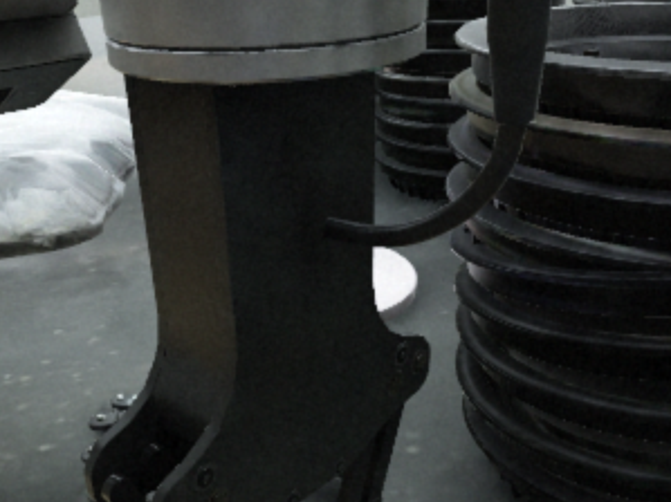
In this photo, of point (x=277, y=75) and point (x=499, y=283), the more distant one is point (x=499, y=283).
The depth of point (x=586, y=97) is 8.8 in.
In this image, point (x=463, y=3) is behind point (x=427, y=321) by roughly 3.7 in.
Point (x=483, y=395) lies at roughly 10.5 in from the camera.
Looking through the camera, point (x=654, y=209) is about 8.3 in away.
